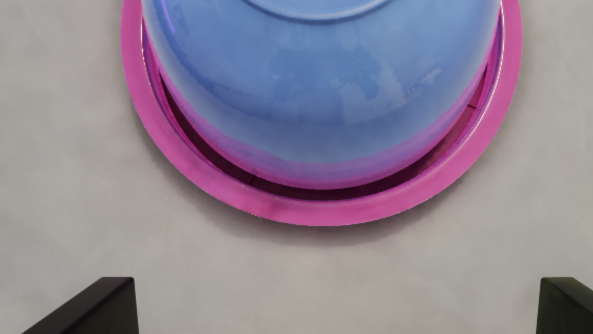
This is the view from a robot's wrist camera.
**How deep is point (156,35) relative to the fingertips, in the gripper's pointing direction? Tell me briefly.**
Something like 4.7 cm.

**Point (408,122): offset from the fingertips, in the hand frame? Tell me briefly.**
Approximately 2.4 cm right, 4.0 cm up and 4.4 cm forward.

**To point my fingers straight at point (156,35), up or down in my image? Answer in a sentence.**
That's a move up.

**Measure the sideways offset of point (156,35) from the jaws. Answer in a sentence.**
It's 6.0 cm left.

